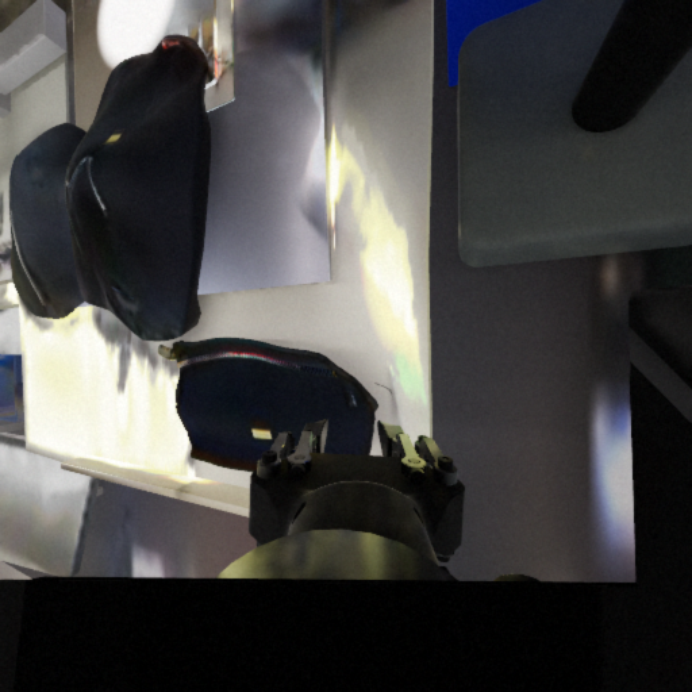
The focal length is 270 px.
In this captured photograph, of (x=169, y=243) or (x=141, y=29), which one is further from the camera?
(x=141, y=29)

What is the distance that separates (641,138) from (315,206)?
768 mm

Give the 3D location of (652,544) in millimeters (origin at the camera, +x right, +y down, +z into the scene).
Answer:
(15, 10, 14)

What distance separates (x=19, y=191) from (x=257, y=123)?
40.9 cm

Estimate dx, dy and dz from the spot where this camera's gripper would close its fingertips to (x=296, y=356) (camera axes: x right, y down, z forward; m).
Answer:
(-0.056, -0.057, 0.041)

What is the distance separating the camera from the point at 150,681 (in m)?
0.014

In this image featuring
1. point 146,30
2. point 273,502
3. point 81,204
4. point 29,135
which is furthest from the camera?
point 29,135

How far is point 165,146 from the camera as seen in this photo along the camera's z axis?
0.323 meters

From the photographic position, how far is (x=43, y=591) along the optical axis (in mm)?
14

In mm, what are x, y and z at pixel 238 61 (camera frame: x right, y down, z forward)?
(-130, -344, 330)

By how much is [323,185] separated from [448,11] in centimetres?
90.7

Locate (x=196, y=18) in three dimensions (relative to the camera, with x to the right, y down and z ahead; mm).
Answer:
(-189, -415, 346)

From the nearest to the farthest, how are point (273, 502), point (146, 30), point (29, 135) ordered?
point (273, 502)
point (146, 30)
point (29, 135)

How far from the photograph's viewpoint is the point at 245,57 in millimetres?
326

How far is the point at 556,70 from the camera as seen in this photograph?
628 millimetres

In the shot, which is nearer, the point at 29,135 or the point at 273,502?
the point at 273,502

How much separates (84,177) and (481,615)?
0.482 meters

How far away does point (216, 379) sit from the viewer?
0.345 meters

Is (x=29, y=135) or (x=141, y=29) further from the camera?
(x=29, y=135)

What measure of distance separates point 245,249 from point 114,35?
415 millimetres

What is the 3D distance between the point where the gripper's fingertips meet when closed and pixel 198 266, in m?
0.280

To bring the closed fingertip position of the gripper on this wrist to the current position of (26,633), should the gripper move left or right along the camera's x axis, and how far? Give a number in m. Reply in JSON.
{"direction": "left", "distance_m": 0.022}

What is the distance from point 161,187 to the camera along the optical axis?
0.323m

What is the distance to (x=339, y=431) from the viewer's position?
0.294 meters

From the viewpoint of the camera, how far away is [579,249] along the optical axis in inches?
27.78

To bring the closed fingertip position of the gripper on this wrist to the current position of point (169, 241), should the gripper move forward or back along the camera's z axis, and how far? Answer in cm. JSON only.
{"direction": "forward", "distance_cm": 9.8}

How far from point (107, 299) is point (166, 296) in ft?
0.380
